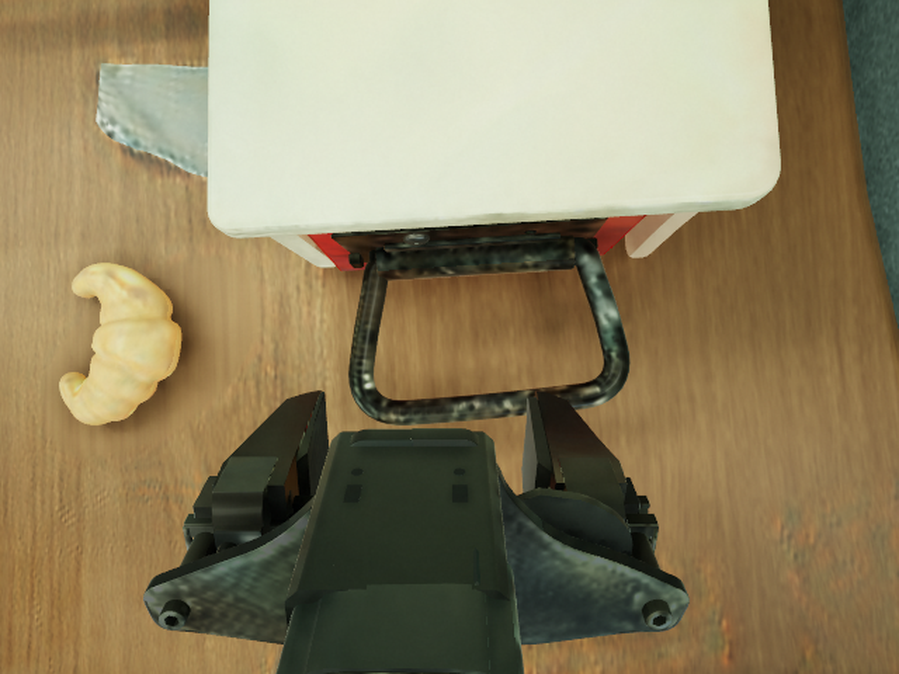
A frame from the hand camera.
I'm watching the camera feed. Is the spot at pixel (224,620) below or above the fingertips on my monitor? below
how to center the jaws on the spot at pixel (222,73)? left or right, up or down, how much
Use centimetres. left by 5.6 cm and up by 8.9 cm
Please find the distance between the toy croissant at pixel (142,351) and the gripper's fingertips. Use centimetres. 13.6 cm
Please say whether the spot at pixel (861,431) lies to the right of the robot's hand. yes
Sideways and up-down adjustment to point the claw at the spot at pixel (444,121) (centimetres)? right by 0.5 cm and up by 7.8 cm
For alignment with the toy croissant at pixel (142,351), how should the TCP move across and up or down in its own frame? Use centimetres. left by 11.2 cm and down by 1.3 cm
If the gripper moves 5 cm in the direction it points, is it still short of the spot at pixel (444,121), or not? no
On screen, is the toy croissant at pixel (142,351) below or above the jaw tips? above
